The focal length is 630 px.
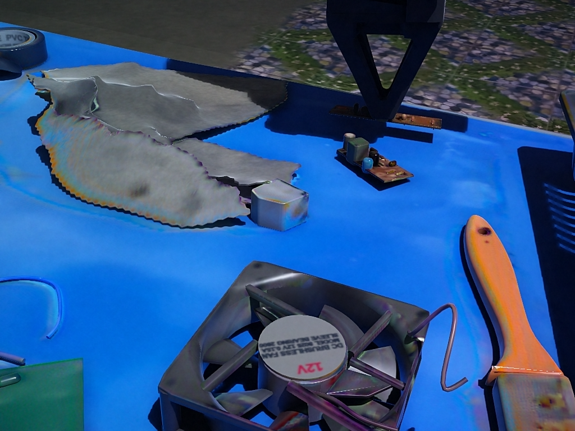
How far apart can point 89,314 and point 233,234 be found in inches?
3.39

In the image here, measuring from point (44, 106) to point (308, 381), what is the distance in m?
0.316

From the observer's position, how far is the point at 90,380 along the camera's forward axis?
9.70 inches

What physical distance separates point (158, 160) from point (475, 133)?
0.225 meters

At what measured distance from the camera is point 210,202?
33.4 cm

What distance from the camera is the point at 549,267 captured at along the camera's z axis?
32.1 centimetres

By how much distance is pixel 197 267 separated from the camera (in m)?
0.307

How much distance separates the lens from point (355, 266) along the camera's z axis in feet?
1.029

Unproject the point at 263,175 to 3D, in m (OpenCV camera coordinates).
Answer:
(-0.014, -0.023, 0.364)

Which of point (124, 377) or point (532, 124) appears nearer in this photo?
point (124, 377)

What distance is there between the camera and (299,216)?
33.7 cm

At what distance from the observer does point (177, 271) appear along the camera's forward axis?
30.4 centimetres

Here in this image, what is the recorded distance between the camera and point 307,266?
0.311 m

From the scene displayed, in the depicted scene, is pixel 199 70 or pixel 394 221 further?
pixel 199 70

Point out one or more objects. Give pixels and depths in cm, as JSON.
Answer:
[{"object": "small brown board", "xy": [355, 152], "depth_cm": 38.4}, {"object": "black cooling fan", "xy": [292, 372], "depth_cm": 22.1}, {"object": "grey rag", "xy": [142, 120], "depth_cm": 39.7}, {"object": "orange handled brush", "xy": [536, 398], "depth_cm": 23.5}, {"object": "narrow orange circuit board", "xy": [416, 120], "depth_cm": 42.4}, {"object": "small block", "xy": [282, 212], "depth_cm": 32.8}]

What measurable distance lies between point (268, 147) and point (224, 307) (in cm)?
17.9

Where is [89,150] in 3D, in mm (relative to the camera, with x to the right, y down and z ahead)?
(-111, -37, 354)

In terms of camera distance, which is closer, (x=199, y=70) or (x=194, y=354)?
(x=194, y=354)
